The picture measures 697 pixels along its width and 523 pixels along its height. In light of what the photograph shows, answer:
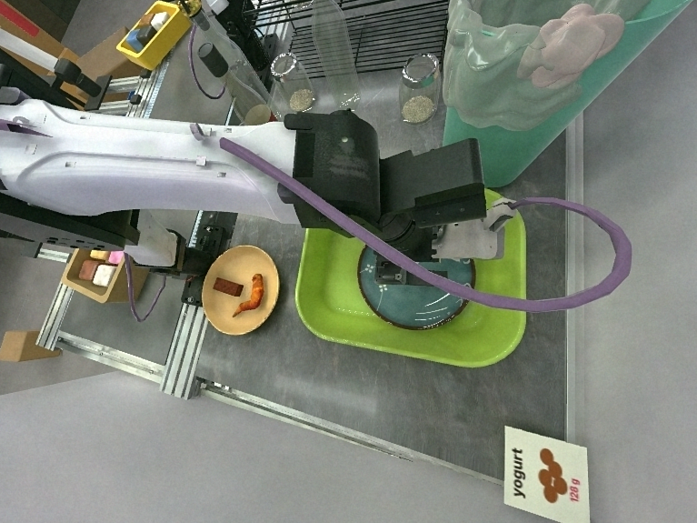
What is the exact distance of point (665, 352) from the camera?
0.258 meters

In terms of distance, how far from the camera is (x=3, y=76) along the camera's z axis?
0.137 metres

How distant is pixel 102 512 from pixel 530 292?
0.647 m

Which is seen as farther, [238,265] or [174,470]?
[238,265]

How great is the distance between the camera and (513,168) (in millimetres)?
370

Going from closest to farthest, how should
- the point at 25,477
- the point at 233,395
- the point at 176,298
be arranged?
1. the point at 25,477
2. the point at 233,395
3. the point at 176,298

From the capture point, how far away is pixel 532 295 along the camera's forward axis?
386mm

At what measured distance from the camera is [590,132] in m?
0.422

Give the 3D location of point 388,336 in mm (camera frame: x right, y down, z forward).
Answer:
(65, 127, 376)

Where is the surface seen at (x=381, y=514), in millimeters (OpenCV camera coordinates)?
(42, 333, 295)

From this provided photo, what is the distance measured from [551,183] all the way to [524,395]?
1.229 ft

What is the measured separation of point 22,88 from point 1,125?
49mm

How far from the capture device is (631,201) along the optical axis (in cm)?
32.3

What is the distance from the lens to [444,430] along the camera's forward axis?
0.377 metres

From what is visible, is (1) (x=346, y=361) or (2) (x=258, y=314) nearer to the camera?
(1) (x=346, y=361)

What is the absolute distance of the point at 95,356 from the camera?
595mm

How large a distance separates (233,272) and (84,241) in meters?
0.345
